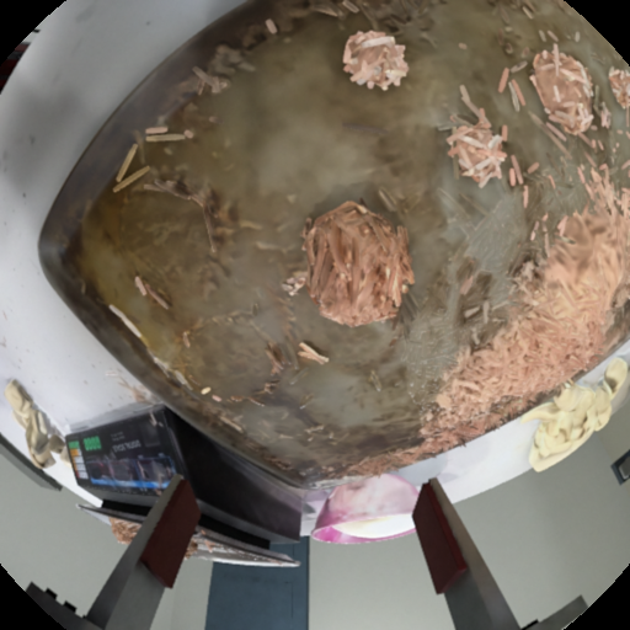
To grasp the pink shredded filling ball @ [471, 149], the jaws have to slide right.
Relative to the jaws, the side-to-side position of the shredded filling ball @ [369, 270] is 3 centimetres right.
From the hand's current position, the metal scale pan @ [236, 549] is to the left.
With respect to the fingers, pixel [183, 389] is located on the left.
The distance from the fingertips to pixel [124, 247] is 20 centimetres.
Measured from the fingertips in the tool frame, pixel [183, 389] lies 12 centimetres left, 3 centimetres down and 14 centimetres forward.
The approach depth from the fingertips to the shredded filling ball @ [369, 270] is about 7 centimetres.
